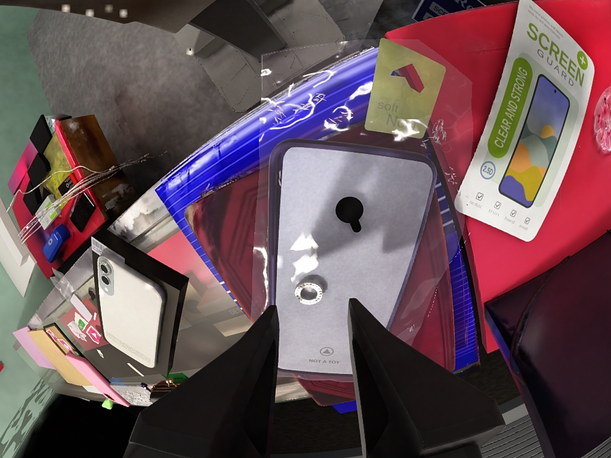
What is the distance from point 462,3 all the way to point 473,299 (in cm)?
168.3

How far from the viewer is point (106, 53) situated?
101.8cm

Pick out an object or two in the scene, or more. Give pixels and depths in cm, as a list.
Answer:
- clear floral phone case (132, 393): 34.5 cm
- white smartphone (123, 328): 22.0 cm
- pink phone case (99, 382): 35.2 cm
- screen guard package (505, 155): 13.4 cm
- blue container (59, 236): 70.9 cm

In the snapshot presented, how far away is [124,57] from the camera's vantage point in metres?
1.033

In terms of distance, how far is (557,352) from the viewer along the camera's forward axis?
0.113 meters

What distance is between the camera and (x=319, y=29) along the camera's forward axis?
0.761m

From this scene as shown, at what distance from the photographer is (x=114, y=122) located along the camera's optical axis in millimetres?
1204

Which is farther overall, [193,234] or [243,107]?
[243,107]

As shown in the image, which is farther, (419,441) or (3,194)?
(3,194)

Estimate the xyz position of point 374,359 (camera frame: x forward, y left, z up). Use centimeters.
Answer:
(6.5, -1.9, -3.5)

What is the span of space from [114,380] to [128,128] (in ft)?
4.502

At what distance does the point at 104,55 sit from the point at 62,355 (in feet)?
5.214

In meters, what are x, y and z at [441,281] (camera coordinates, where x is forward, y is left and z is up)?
(0.146, -0.082, -0.031)

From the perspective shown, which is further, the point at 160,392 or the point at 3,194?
the point at 3,194

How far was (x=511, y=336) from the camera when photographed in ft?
0.488

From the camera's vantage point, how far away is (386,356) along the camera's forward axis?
61 millimetres

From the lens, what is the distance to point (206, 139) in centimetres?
122.1

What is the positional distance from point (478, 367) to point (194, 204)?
29.7 centimetres
